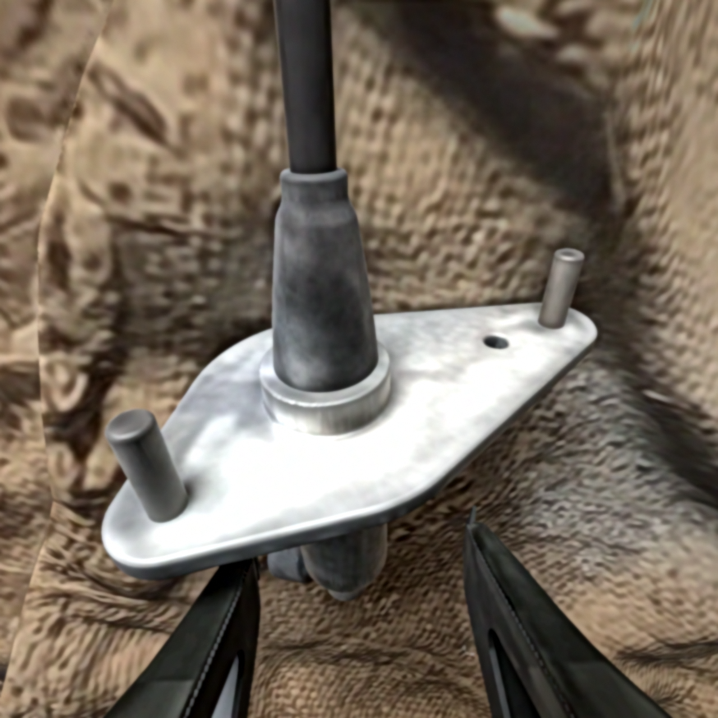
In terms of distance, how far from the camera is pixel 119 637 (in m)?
0.18

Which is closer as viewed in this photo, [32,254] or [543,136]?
[543,136]

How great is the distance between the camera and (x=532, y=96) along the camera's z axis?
8.2 cm

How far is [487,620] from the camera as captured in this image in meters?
0.08

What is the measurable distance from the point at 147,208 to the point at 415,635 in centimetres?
21.4

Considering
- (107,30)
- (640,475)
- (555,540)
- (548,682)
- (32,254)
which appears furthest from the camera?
(555,540)

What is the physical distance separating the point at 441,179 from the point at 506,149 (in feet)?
0.05

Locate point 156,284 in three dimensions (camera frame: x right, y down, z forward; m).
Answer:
(-0.045, -0.017, 0.098)

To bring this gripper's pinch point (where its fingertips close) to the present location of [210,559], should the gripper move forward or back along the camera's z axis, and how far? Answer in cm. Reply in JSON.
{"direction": "back", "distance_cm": 3.3}

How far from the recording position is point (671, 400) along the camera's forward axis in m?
0.13

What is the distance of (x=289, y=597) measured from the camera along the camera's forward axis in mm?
182

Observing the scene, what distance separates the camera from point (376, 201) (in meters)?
0.10

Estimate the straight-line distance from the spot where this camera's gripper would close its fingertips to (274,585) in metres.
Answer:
0.10

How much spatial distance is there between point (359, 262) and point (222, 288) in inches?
1.73

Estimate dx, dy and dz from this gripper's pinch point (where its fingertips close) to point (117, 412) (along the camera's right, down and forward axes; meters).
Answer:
(-0.066, -0.027, 0.021)

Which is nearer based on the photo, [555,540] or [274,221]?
[274,221]

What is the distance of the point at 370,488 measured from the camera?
7.0 cm

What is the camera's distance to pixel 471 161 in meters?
0.10

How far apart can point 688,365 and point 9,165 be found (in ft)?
0.59

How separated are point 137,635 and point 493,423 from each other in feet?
0.61

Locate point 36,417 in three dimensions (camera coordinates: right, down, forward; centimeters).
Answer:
(-9.8, 1.8, 13.3)

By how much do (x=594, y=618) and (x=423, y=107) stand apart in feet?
0.70

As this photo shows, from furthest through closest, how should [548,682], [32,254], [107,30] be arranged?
1. [32,254]
2. [107,30]
3. [548,682]

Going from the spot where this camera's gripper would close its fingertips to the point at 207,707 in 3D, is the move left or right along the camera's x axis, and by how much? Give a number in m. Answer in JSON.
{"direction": "left", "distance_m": 0.022}

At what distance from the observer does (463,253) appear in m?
0.11

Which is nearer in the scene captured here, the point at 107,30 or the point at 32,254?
the point at 107,30

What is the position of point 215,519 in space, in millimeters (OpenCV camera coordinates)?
(-22, 24, 67)
